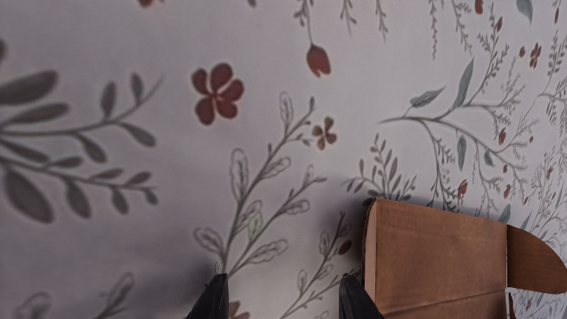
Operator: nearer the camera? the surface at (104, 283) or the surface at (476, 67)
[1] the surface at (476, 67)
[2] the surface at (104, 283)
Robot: [2] the surface at (104, 283)
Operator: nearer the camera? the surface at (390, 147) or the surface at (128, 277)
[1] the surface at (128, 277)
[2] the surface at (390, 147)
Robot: [1] the surface at (128, 277)
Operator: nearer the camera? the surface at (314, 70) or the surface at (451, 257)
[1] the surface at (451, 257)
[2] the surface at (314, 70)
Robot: [2] the surface at (314, 70)
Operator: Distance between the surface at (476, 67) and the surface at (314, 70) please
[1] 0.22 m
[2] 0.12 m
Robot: [2] 0.12 m
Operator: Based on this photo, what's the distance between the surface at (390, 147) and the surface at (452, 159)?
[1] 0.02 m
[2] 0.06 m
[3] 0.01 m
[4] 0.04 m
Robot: [2] 0.06 m
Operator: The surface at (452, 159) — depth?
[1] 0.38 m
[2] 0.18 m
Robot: [2] 0.18 m
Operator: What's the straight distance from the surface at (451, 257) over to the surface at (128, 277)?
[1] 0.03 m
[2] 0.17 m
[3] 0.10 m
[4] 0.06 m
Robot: [2] 0.17 m
